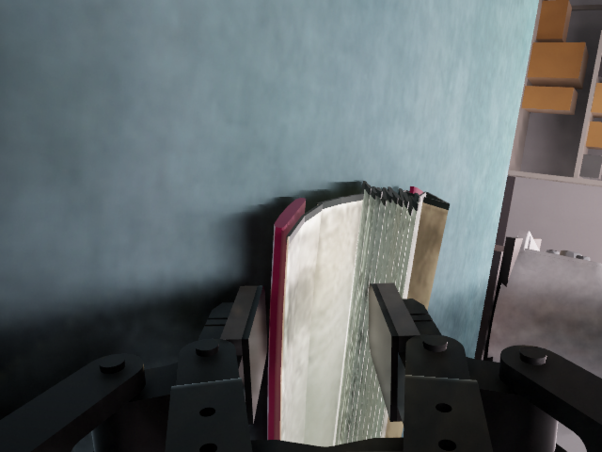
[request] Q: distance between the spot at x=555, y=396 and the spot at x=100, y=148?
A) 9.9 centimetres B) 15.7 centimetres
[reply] A
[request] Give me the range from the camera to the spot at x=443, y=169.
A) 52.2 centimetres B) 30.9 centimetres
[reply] B
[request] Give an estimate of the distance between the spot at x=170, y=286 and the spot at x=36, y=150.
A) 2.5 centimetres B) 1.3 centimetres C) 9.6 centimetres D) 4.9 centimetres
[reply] D
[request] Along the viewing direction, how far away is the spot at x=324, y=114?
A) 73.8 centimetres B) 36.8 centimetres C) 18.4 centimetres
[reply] C
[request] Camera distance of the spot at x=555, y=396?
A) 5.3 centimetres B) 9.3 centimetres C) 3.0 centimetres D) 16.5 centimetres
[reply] B
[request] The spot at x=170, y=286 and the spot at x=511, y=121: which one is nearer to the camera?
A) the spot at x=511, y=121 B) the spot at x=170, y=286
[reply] B
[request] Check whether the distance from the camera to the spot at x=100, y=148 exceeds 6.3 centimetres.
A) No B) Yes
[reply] B
